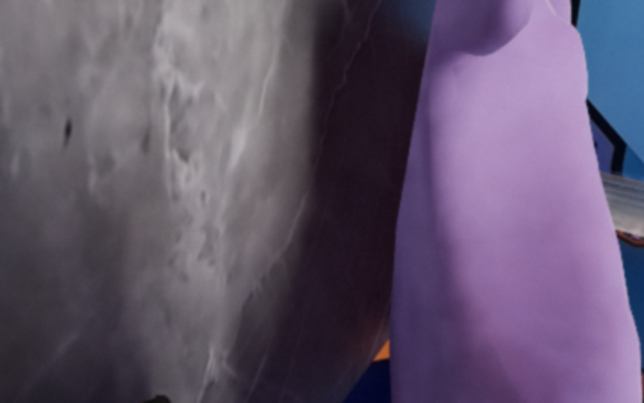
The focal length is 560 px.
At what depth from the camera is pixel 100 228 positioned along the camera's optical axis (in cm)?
11.6

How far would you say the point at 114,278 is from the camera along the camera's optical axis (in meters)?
0.12

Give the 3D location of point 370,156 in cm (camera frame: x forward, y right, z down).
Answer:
(21.1, 2.0, -1.8)

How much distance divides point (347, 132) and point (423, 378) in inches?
3.78

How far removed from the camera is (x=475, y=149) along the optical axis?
103 mm

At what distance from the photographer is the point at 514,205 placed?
3.85 inches

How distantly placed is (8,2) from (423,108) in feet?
0.24

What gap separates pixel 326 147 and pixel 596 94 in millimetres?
427

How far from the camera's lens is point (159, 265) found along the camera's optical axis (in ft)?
0.44

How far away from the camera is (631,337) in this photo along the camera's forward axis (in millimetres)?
77

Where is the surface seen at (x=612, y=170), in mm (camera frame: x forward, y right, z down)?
(529, 289, -33)

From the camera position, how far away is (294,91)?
0.16m

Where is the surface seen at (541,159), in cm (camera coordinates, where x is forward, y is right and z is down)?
(10.0, 4.1, -0.8)

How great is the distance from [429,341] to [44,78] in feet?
0.26

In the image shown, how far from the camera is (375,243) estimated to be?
0.24 meters

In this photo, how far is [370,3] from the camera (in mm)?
179
